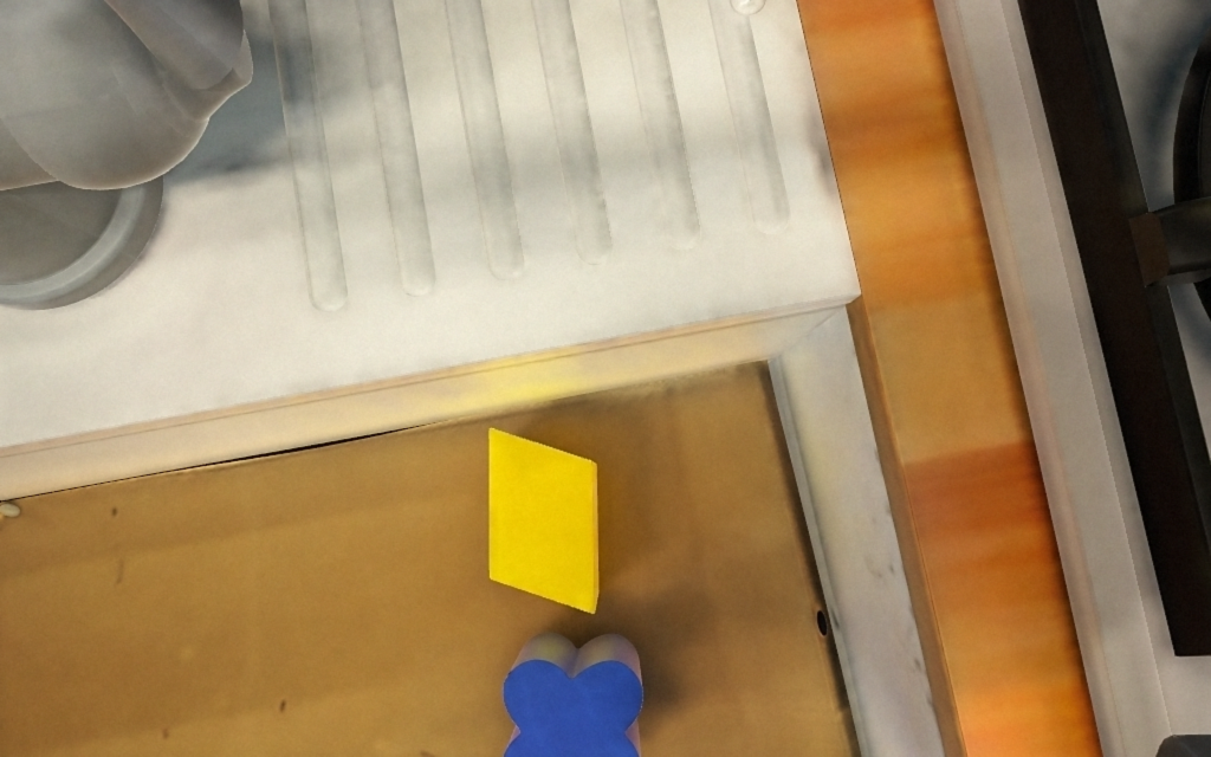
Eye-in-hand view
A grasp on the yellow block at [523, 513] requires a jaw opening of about three centimetres.
